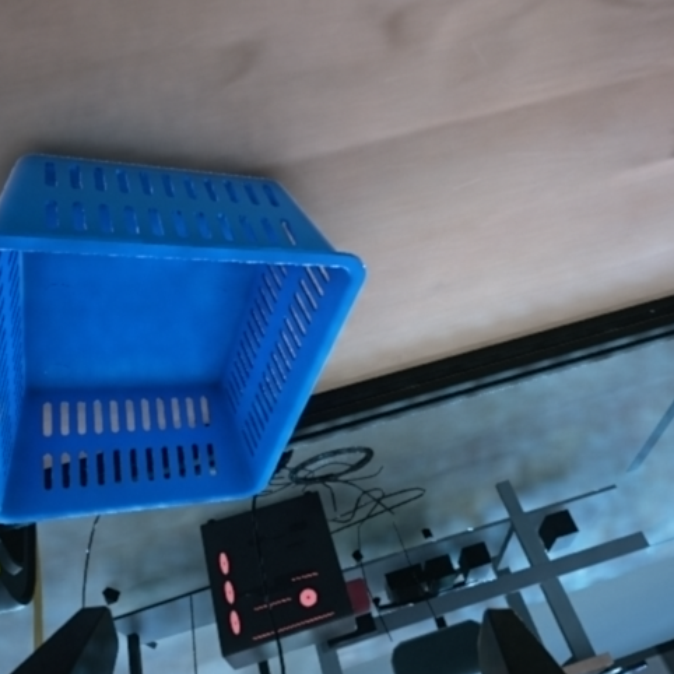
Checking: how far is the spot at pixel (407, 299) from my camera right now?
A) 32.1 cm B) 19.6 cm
A
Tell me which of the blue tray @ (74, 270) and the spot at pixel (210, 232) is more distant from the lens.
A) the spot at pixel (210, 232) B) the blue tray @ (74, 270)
B
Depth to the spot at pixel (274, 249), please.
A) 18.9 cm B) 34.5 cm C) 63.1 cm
A
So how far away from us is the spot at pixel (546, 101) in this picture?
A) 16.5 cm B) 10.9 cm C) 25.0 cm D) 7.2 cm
C
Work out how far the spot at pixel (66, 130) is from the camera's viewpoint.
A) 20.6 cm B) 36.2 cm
A
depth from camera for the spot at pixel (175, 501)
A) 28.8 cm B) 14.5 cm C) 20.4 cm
A
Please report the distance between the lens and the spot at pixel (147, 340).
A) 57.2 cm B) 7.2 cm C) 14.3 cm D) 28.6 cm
D
